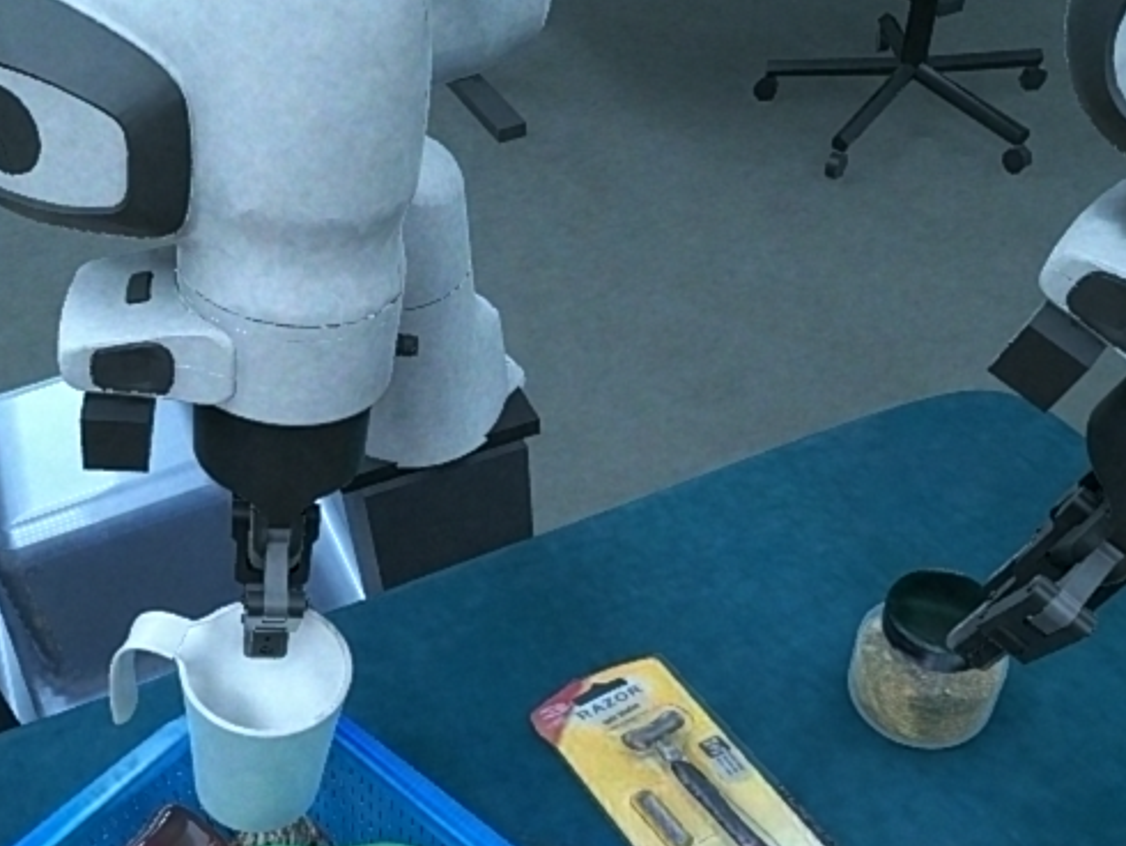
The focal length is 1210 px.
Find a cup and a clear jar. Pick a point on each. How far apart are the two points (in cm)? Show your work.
Cup: at (274, 702), depth ≈ 64.3 cm
Clear jar: at (895, 697), depth ≈ 72.6 cm
Gap across the image ≈ 36.0 cm
Depth gap = 72.6 − 64.3 = 8.3 cm
Distance = √(gap across the image² + depth gap²) = √(36.0² + 8.3²) = 36.9 cm
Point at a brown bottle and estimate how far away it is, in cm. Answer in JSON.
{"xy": [184, 844], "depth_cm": 64.3}
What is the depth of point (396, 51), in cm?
38.8
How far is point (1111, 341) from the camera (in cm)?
40.5
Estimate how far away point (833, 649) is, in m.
0.81
